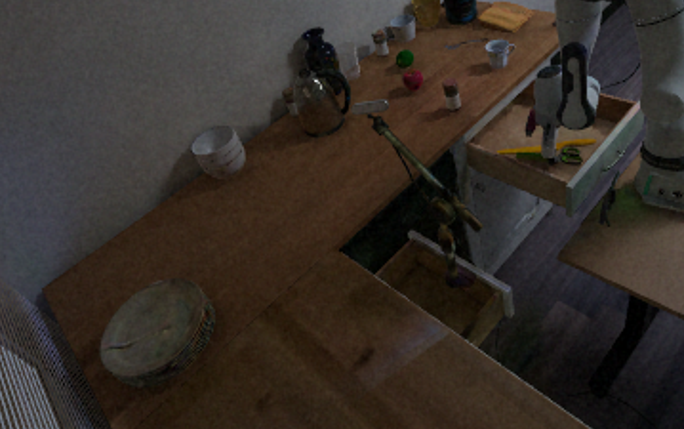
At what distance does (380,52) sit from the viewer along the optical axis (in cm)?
197.9

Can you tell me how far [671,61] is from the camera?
3.362 feet

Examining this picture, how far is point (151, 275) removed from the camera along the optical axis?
150.8cm

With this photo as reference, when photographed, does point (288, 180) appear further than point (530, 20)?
No

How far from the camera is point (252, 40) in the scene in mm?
1688

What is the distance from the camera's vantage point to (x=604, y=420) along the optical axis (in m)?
1.736

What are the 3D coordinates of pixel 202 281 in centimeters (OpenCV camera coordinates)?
(-37.3, 17.8, 143.1)

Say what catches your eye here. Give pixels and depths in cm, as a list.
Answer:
- silver kettle (322, 103): 165.1 cm

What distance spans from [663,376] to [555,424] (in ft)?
3.808

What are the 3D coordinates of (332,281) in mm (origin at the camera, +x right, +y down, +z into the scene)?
(-13, 166, 1297)

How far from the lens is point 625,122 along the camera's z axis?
4.853ft

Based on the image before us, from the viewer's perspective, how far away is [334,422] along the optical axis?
105.4cm

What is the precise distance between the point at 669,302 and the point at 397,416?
682mm

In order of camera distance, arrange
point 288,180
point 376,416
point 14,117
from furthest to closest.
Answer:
point 288,180
point 14,117
point 376,416

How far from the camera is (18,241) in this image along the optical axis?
1.506 m

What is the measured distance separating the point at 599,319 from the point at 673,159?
0.970 m

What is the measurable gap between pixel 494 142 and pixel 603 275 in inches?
27.14

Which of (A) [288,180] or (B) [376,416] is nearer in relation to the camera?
(B) [376,416]
